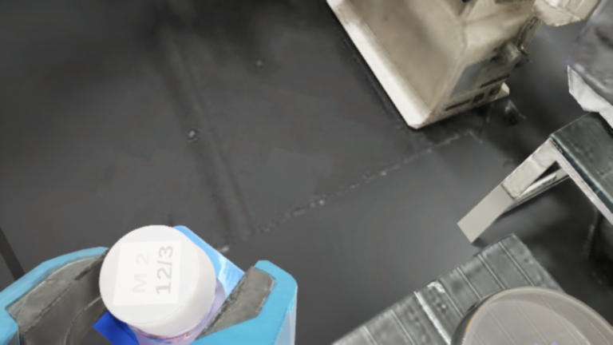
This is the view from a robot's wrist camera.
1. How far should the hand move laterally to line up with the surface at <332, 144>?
Right: 5.0cm
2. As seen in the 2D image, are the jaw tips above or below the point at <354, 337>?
Above
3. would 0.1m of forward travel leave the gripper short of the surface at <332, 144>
Yes
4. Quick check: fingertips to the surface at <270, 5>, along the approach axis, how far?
~40.5cm
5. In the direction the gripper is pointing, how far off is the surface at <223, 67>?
~32.2cm
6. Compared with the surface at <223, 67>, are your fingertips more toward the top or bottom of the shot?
Bottom
